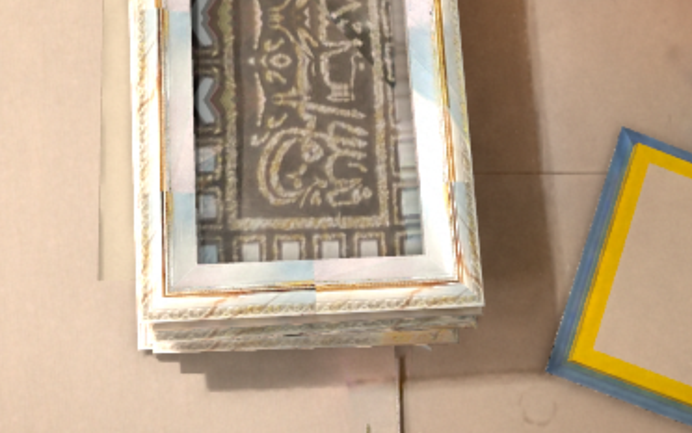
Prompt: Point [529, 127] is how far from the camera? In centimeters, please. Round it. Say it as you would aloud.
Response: one hundred twenty-two centimetres

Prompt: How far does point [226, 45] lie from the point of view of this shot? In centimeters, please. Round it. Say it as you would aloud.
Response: one hundred one centimetres

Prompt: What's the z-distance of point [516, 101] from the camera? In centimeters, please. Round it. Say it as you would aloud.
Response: one hundred twenty-three centimetres

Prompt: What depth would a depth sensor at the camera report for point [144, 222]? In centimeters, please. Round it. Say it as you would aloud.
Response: ninety-five centimetres

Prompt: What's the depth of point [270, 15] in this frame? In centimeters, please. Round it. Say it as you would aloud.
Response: one hundred two centimetres

